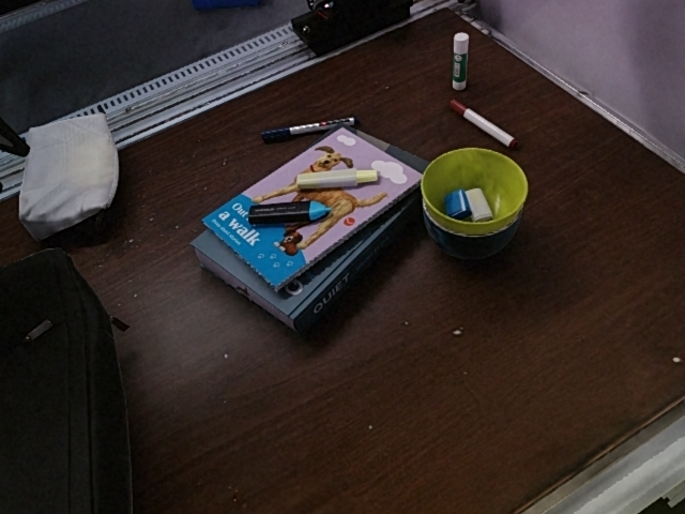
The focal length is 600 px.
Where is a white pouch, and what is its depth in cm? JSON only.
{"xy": [62, 189], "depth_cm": 77.9}
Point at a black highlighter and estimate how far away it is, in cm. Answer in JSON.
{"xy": [276, 213], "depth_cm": 69.0}
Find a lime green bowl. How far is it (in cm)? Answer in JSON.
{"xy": [460, 170], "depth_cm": 69.6}
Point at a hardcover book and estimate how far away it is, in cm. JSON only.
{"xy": [216, 255], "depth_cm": 68.8}
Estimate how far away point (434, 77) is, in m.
0.91
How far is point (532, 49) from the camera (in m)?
0.98
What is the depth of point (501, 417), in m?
0.57
